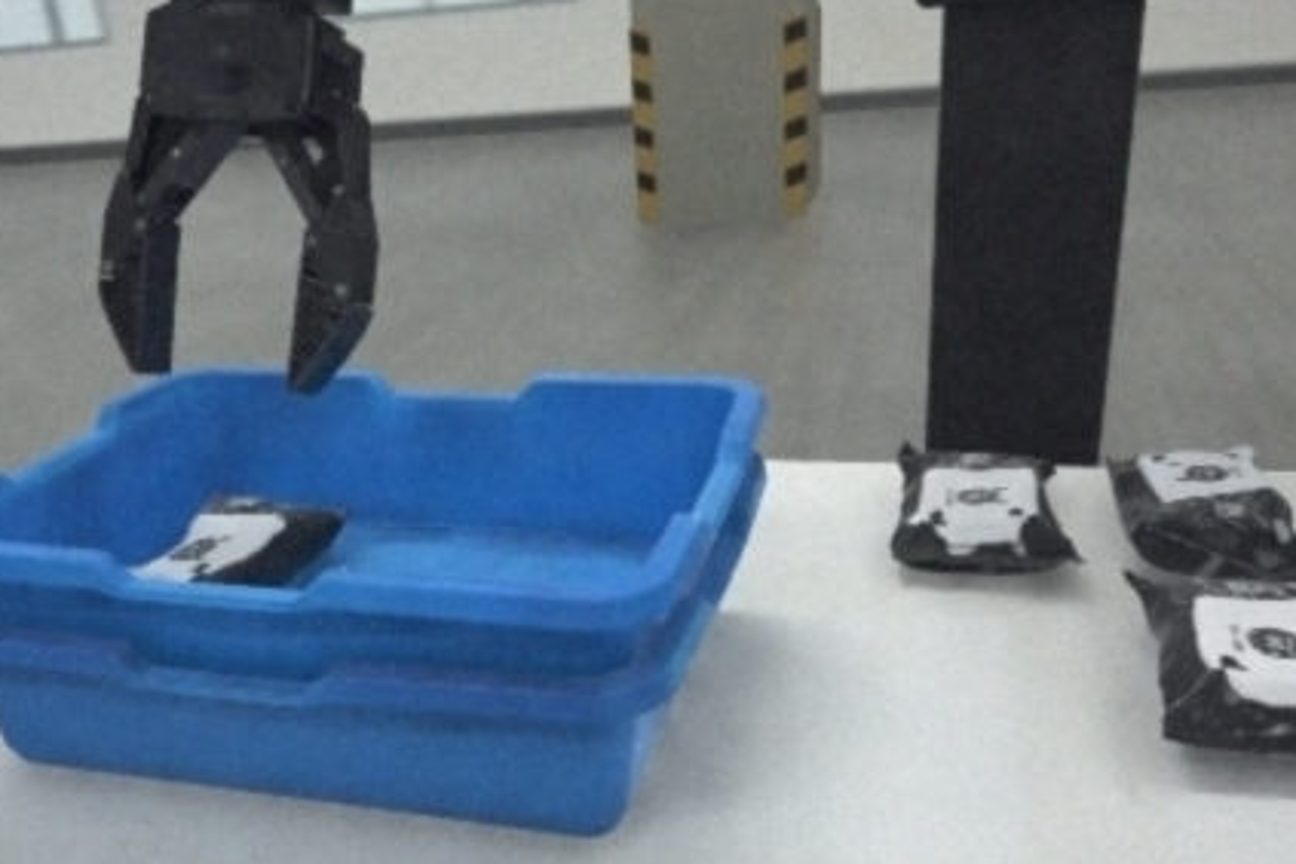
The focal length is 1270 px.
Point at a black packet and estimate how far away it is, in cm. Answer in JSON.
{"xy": [932, 528], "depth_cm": 63.2}
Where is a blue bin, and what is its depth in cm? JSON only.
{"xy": [341, 721], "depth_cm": 45.8}
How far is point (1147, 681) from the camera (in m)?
0.525
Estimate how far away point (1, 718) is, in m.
0.526
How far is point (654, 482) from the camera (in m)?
0.603
